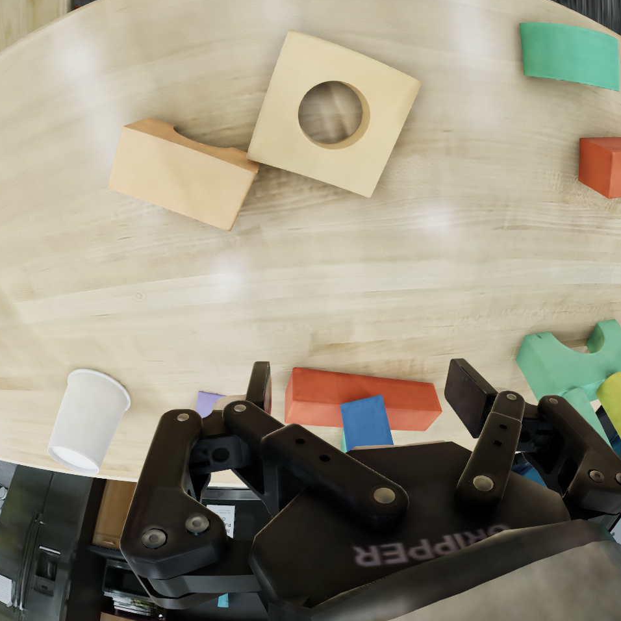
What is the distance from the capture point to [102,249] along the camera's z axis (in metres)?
0.219

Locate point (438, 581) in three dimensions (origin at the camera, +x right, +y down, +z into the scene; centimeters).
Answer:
(1.7, 3.3, 3.1)

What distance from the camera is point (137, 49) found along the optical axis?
14.0cm

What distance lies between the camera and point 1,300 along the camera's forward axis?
0.769 ft

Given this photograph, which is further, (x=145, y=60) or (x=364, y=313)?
(x=364, y=313)

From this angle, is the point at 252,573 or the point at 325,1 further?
the point at 325,1

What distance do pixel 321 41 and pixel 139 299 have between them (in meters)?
0.223

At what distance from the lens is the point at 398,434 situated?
39.9cm

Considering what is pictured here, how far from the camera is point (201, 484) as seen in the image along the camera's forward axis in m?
0.099

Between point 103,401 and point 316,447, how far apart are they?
29.6cm

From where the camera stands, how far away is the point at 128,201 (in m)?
0.200

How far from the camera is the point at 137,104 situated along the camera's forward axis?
161 millimetres

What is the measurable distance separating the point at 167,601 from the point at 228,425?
58mm

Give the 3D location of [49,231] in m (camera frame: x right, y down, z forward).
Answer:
(-0.198, -0.064, 0.203)

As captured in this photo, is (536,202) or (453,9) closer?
(453,9)

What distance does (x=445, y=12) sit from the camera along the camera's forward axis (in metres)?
0.136

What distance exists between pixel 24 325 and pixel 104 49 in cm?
26.6
